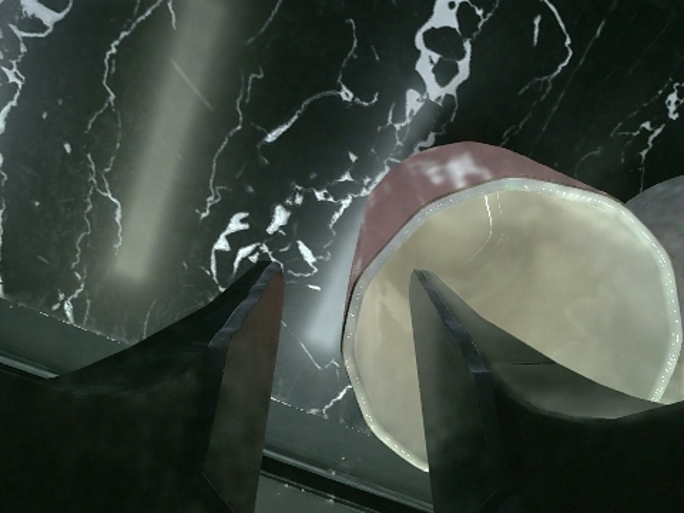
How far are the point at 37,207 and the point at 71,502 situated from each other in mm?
234

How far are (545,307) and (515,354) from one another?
12.4cm

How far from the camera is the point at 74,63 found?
226 mm

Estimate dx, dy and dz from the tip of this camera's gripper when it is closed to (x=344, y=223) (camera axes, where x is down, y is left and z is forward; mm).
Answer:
(-16, 1, 103)

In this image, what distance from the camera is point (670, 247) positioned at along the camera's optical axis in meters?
0.177

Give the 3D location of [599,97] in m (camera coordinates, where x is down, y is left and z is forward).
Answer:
(-0.064, -0.104, 0.222)

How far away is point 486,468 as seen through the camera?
7.4cm

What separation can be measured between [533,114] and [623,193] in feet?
0.174

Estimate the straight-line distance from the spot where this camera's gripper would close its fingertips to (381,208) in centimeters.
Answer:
2.8

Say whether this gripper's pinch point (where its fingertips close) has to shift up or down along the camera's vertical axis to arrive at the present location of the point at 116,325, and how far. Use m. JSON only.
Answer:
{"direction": "down", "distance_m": 0.031}

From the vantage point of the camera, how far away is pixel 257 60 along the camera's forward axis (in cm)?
22.2

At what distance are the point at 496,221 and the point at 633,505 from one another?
19.6 cm

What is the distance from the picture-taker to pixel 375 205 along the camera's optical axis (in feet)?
0.565

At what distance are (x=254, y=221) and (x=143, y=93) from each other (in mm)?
69

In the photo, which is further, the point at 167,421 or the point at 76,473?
the point at 167,421

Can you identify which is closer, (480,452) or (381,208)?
(480,452)

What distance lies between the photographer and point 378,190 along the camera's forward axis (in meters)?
0.188

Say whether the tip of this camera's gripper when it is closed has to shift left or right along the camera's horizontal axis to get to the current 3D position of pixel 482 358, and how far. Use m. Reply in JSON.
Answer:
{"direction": "right", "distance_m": 0.020}

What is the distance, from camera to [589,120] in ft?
0.738

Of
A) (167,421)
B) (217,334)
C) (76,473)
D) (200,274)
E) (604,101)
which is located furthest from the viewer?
(200,274)

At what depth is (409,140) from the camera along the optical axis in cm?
23.1

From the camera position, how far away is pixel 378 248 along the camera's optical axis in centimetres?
13.0

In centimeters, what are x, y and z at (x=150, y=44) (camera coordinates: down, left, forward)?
(-8.4, 7.6, 22.2)

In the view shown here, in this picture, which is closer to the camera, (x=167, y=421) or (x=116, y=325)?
(x=167, y=421)

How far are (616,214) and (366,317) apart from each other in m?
0.081

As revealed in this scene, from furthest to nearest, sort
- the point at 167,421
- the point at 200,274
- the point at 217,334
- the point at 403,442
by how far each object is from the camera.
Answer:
1. the point at 200,274
2. the point at 403,442
3. the point at 217,334
4. the point at 167,421

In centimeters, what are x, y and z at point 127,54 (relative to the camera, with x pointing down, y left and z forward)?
(-8.1, 8.6, 22.4)
